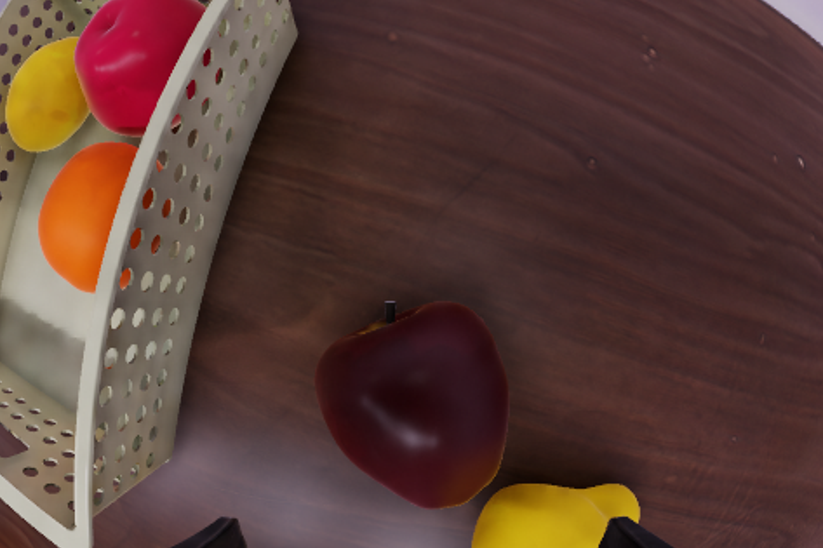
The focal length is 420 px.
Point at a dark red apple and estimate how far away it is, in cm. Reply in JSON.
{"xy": [428, 369], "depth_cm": 12.3}
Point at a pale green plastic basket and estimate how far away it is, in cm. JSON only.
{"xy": [110, 383], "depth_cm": 12.7}
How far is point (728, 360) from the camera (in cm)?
18.8
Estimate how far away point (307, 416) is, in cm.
19.2
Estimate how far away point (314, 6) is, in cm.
20.7
